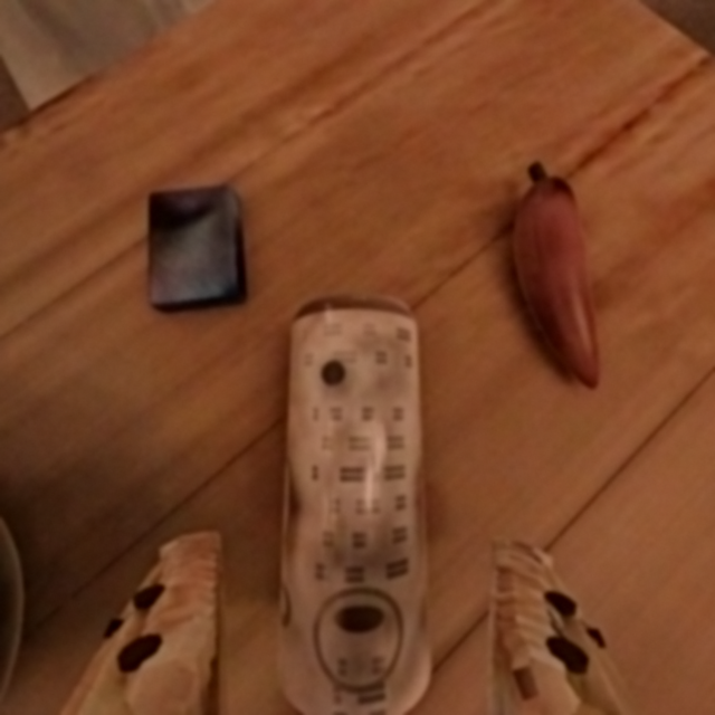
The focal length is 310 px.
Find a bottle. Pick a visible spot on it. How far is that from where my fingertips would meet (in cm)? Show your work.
Where the fingertips would meet: pixel (357, 541), depth ≈ 13.8 cm
Bottle: pixel (348, 668), depth ≈ 10.5 cm
Ahead = object depth − fingertip depth = 10.5 − 13.8 = -3.3 cm
Right of the fingertips ≈ -0.3 cm
Down from the fingertips ≈ 2.4 cm
Straight-line distance = √(ahead² + right² + down²) = √((-3.3)² + (-0.3)² + 2.4²) = 4.1 cm
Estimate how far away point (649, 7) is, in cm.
85.5
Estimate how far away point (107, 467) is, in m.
0.18
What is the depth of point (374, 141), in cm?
22.6
